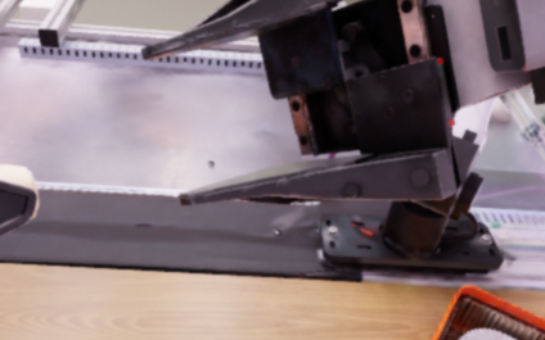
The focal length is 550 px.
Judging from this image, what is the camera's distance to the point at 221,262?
0.598 m

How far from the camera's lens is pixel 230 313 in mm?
547

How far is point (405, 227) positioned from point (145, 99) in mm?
465

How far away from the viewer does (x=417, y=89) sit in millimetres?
255

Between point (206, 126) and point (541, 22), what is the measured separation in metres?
0.642

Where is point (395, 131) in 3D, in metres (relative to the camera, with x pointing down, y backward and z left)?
(-0.018, -0.268, -0.058)

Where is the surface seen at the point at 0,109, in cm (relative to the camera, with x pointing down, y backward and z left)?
(-8.9, -79.4, 40.0)

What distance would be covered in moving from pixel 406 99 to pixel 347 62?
4.9 cm

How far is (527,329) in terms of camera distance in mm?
518

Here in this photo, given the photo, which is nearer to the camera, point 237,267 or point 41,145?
point 237,267

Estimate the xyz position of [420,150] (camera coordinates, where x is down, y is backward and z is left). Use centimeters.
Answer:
(-0.9, -26.1, -6.8)

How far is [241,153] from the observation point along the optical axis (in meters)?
0.771

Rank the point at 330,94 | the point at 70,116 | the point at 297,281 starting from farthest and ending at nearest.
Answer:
the point at 70,116 > the point at 297,281 > the point at 330,94

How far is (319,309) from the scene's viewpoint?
0.565 meters

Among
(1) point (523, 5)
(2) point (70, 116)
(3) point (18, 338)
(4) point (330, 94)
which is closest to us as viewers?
(1) point (523, 5)

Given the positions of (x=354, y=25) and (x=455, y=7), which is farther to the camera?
(x=354, y=25)

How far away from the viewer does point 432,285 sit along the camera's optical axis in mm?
618

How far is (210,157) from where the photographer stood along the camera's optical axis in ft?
2.479

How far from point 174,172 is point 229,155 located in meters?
0.085

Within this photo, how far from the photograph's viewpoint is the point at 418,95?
0.255 m

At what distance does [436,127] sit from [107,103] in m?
0.676

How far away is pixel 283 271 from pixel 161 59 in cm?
49.5

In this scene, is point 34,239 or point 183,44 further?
point 34,239
